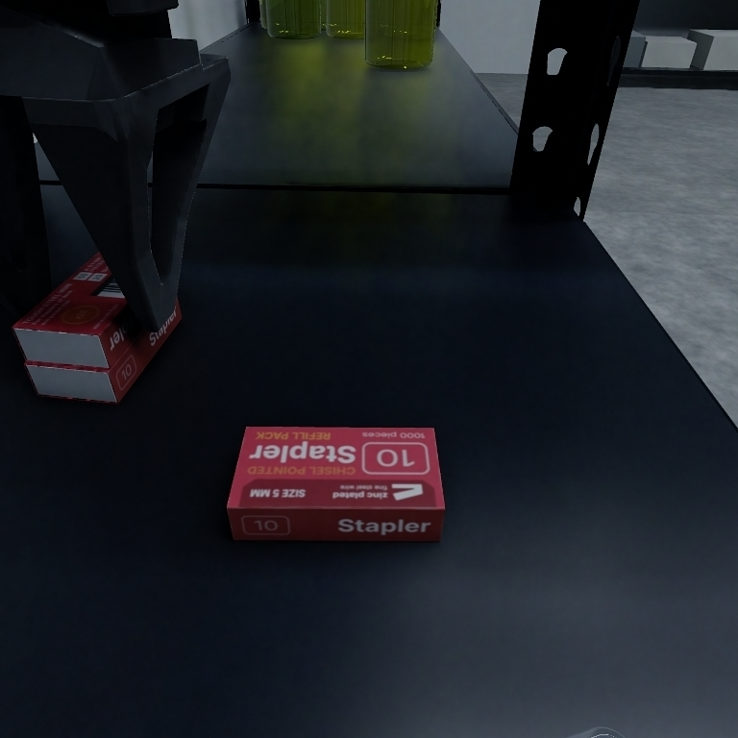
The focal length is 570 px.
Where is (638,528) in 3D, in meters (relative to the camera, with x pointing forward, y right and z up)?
(0.144, 0.068, -0.040)

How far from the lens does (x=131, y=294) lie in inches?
6.35

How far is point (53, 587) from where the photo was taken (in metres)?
0.13

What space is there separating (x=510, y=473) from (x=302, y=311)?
0.351 feet

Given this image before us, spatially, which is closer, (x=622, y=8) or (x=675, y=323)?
(x=622, y=8)

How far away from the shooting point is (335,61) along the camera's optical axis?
27.86 inches

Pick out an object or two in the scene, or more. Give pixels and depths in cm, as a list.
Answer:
- red staple box (354,465): 14.1 cm

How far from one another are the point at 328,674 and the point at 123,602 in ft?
0.16

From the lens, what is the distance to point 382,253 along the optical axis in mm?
267

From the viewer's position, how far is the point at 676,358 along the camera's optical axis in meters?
0.20

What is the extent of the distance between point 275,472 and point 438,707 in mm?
62

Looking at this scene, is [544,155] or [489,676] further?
[544,155]

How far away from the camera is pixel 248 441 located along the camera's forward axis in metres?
0.15

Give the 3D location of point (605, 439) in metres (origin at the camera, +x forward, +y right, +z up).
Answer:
(0.169, 0.071, -0.021)

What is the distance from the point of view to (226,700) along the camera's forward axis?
11.0 centimetres

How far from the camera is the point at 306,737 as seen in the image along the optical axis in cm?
10.5

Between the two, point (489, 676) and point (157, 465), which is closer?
point (489, 676)

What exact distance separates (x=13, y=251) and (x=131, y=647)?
0.428 ft
